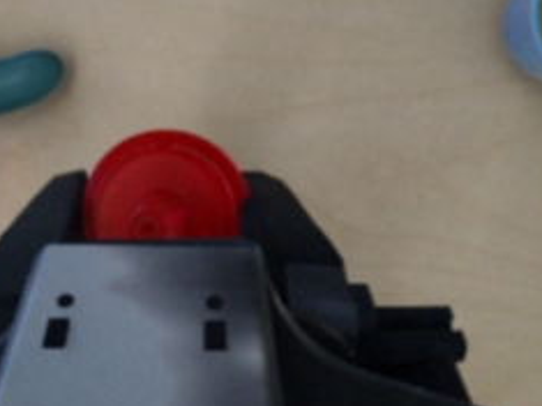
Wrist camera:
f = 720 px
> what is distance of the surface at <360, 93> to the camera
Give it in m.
Approx. 0.290 metres
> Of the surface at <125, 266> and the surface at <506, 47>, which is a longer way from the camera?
The surface at <506, 47>
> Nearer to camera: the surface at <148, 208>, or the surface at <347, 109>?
The surface at <148, 208>
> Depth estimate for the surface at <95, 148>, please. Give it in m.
Approx. 0.282 metres
